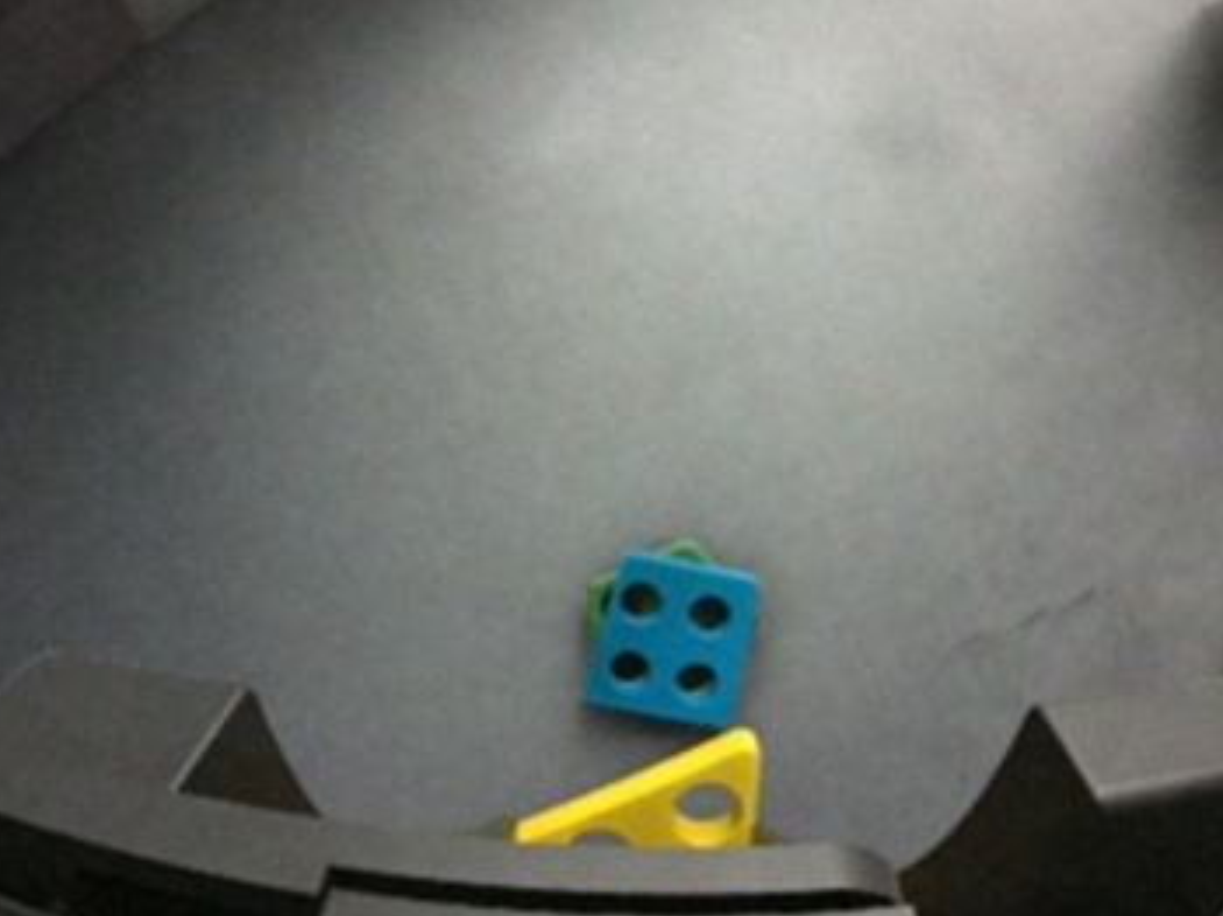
Question: How wide is the blue block at (665, 697) where the fingers would close on it?
A. 4.1 centimetres
B. 8.4 centimetres
Answer: A

Question: If you measured straight from the yellow triangle block at (623, 805) to the blue block at (665, 697) with a ruler, what would you get?
A. 8.8 centimetres
B. 5.5 centimetres
Answer: A

